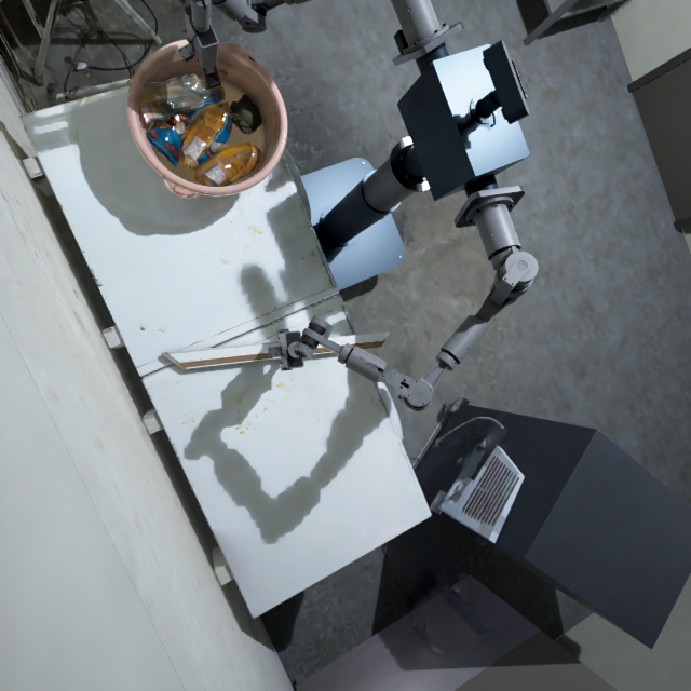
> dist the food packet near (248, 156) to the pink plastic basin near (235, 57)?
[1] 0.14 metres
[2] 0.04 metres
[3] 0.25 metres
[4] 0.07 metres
[3]
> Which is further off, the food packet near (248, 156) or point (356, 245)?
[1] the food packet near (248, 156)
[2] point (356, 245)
[2]
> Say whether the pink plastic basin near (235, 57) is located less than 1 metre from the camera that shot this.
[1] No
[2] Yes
[1]
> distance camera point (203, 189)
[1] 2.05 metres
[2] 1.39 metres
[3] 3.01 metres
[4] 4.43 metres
[2]
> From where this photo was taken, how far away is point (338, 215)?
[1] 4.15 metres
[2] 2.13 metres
[2]
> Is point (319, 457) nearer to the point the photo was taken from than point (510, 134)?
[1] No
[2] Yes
[1]
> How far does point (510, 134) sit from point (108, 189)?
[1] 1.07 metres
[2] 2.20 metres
[1]
